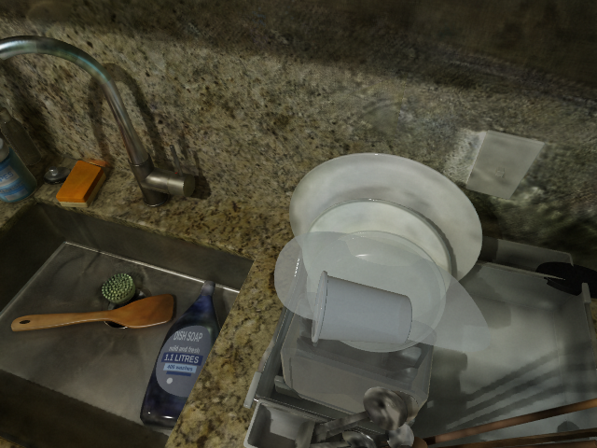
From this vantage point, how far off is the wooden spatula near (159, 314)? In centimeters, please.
About 82.2cm.
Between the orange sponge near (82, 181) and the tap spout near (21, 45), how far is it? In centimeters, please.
About 33.6cm.
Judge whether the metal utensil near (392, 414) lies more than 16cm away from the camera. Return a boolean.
True
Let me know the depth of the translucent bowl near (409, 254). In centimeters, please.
About 49.1cm.
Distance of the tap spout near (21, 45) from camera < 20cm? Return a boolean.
False
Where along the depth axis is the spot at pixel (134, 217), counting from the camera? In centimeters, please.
About 79.9cm.
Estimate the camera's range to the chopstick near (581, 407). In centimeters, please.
About 27.7cm.
